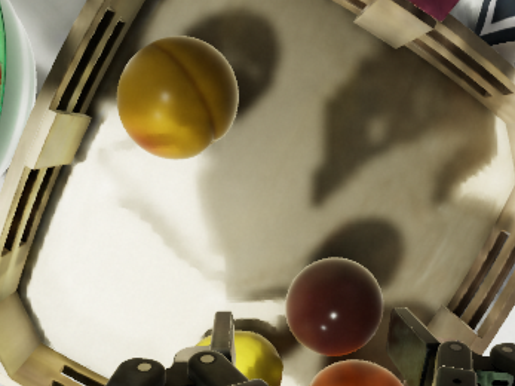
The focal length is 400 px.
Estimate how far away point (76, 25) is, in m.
0.160
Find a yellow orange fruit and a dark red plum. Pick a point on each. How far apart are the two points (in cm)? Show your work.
Yellow orange fruit: at (180, 100), depth ≈ 16.0 cm
Dark red plum: at (337, 290), depth ≈ 19.1 cm
Gap in the image plane ≈ 11.2 cm
Depth gap = 19.1 − 16.0 = 3.1 cm
Straight-line distance = √(gap in the image plane² + depth gap²) = √(11.2² + 3.1²) = 11.6 cm
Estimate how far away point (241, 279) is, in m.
0.236
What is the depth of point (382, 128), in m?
0.217
